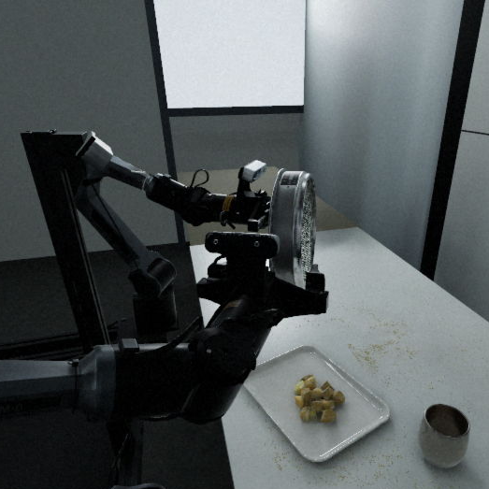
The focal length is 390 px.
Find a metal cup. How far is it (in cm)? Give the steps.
Location: (450, 424)
Opposite edges: (434, 464), (453, 406)
Size in pixels = sqrt((453 - 434)**2 + (464 - 406)**2) = 61 px
Actual size ~ 9.3 cm
Depth = focal length * actual size / size in pixels = 390 * 9.3 / 61 = 59.5 cm
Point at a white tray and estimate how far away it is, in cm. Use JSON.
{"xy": [290, 367], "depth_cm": 82.2}
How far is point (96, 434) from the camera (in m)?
0.694
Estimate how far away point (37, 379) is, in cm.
25.7
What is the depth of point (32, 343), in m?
0.899
